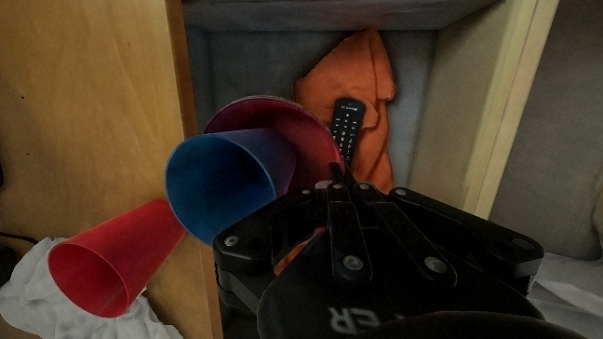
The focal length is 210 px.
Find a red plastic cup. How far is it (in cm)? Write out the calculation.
Pixel: (138, 250)
Endpoints: (104, 222), (138, 295)
Span in the image = √((138 − 104)² + (295 − 222)²) = 81 px
Real span ≈ 6.9 cm
Depth = focal length × real span / span in the image = 210 × 6.9 / 81 = 17.9 cm
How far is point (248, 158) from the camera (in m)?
0.206
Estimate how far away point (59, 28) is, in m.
0.204
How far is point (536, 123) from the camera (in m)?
0.602
